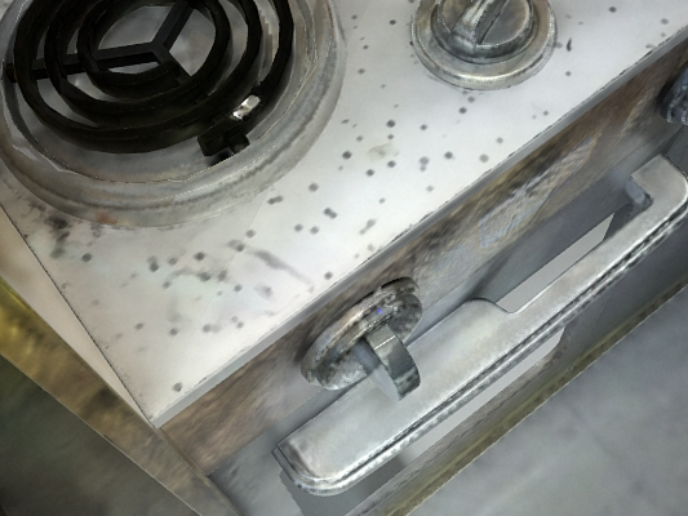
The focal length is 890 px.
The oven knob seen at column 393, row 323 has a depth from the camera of thirty-three centimetres.
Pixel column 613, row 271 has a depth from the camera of forty-three centimetres.
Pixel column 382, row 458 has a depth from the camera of forty centimetres.
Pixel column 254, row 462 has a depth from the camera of forty-one centimetres.
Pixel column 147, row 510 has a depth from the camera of thirty-four centimetres.
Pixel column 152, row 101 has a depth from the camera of thirty-one centimetres.
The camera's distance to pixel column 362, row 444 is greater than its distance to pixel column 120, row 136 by ten centimetres.
